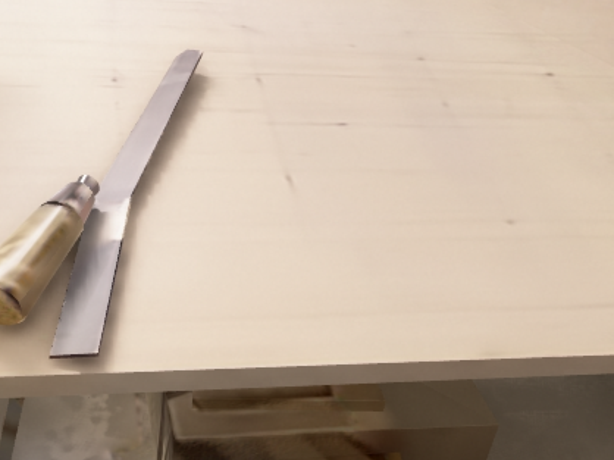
The distance between the lens and the surface at (x=553, y=71) is 77.9 centimeters.
In camera coordinates, the surface at (x=124, y=212) has a depth of 55.9 centimeters.
As the crow flies, the surface at (x=116, y=440) to the surface at (x=466, y=30) is 81.4 centimeters.
Of the surface at (x=116, y=440) and the surface at (x=282, y=238), the one nearer the lens is the surface at (x=282, y=238).
Measured from the camera, the farther of the surface at (x=588, y=413) and the surface at (x=165, y=309) is the surface at (x=588, y=413).
